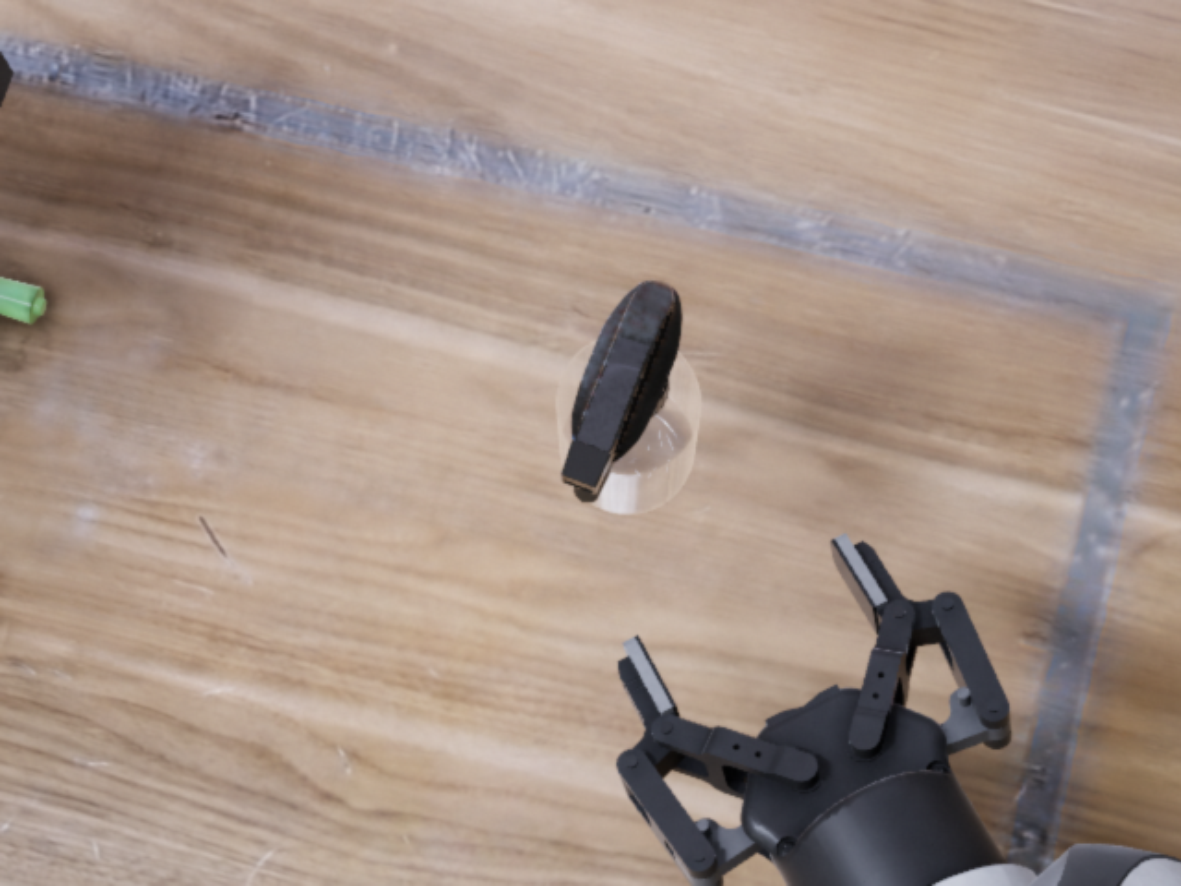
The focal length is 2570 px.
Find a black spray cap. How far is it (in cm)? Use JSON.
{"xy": [637, 377], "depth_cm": 97.4}
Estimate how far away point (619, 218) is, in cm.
117.7
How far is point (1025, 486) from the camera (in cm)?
115.6
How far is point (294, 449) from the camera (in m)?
1.148
